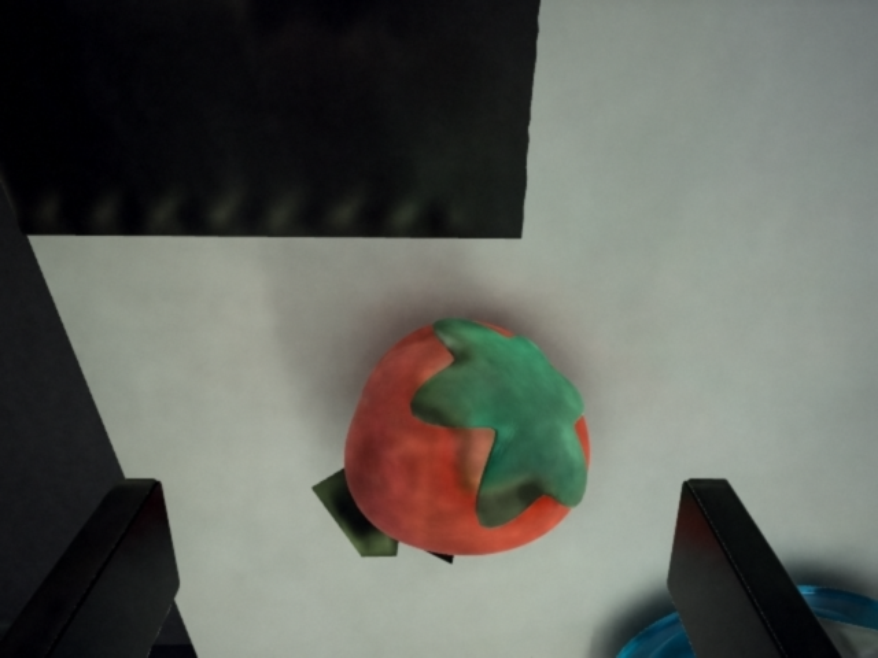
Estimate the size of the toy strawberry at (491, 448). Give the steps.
Actual size ≈ 4.9 cm
Opposite edges: (358, 404), (586, 480)
Size in the image = √((586 - 358)² + (480 - 404)²) = 240 px
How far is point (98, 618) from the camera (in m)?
0.085
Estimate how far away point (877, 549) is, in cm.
21.3
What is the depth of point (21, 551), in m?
1.439
